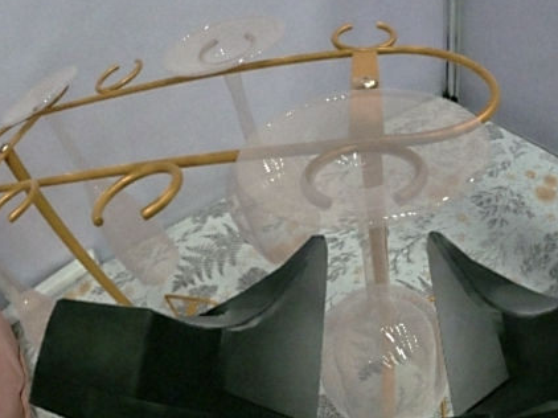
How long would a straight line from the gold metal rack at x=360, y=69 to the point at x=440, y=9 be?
About 717 millimetres

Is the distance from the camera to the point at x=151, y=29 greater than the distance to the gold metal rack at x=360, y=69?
Yes

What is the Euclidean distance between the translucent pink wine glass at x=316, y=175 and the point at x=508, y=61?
About 756 millimetres

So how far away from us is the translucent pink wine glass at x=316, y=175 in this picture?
About 94 millimetres

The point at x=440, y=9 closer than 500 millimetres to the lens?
No

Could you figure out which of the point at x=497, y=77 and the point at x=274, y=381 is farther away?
The point at x=497, y=77

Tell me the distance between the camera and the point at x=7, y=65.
About 415 millimetres

